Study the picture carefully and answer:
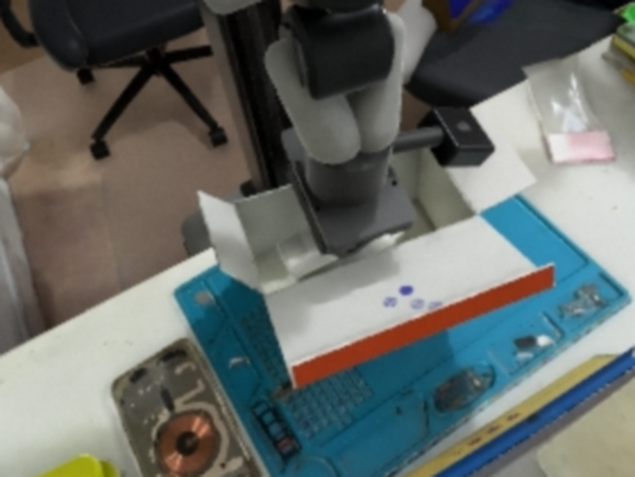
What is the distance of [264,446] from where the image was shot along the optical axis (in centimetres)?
47.4

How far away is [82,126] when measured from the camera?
1773 mm

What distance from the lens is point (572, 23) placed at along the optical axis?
119.7cm

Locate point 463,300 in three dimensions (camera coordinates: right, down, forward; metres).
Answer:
(0.085, 0.034, 0.355)

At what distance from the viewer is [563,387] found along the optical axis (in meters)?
0.438

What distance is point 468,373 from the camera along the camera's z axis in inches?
19.16

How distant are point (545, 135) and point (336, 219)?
32.3 cm

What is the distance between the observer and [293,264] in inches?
18.80

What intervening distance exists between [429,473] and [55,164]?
160.1 centimetres

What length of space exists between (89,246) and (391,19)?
138.8cm

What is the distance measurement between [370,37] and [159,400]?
346 millimetres

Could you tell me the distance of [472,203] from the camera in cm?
45.6

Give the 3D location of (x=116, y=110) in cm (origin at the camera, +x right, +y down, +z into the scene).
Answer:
(-59.9, -38.7, 164.3)

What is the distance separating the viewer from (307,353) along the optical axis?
37.6 cm

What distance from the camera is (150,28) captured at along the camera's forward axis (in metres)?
1.371

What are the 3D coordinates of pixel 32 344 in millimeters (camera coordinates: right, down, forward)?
(-265, 93, 536)
